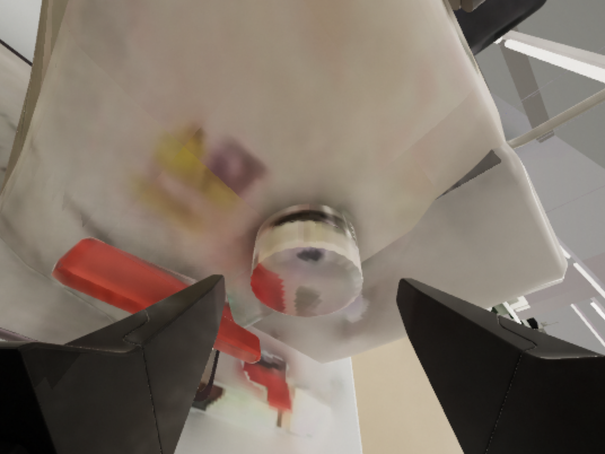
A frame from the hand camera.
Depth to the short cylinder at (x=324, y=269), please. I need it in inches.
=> 4.2
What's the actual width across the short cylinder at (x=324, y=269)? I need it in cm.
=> 4.2
